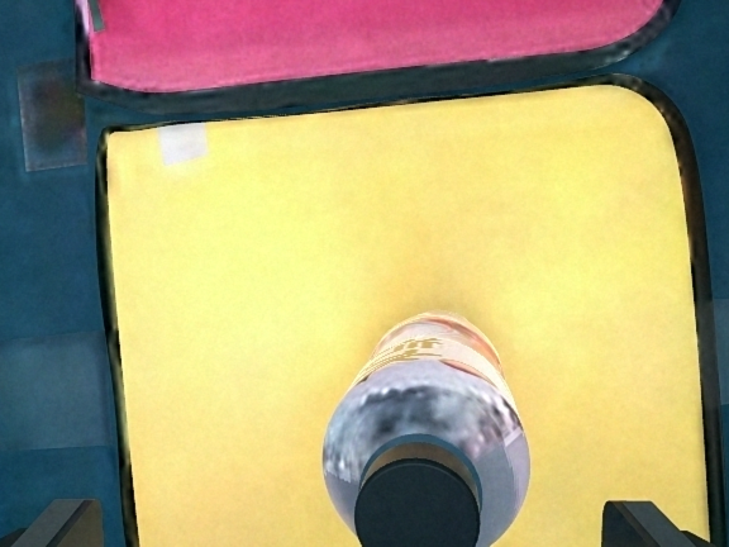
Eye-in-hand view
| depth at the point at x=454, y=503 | 199 millimeters |
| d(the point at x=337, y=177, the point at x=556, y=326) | 131 millimeters |
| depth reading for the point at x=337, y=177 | 407 millimeters |
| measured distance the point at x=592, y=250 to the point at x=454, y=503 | 240 millimeters |
